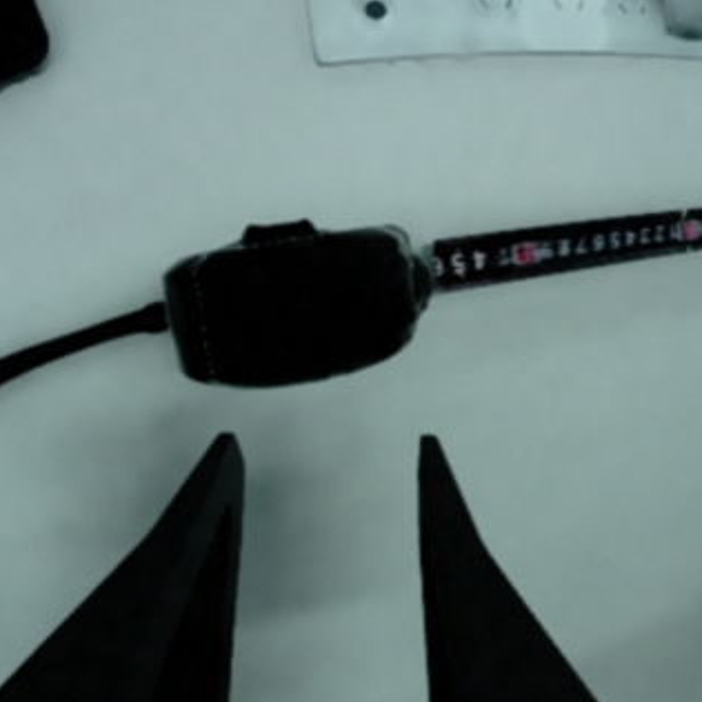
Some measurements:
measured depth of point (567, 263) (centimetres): 24.8
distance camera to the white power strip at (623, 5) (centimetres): 24.2
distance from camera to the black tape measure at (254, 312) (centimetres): 15.7
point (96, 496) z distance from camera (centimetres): 23.9
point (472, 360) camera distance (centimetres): 26.3
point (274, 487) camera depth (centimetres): 25.5
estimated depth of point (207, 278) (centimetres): 15.9
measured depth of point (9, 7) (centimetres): 16.7
